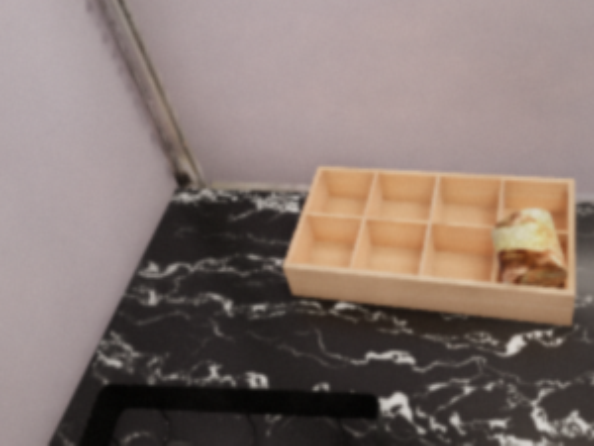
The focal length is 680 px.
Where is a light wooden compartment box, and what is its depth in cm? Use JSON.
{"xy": [424, 236], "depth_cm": 77.9}
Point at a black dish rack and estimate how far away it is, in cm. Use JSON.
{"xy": [103, 405], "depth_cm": 64.4}
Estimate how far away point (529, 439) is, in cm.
62.7
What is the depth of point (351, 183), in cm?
85.8
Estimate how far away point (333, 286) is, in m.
0.756
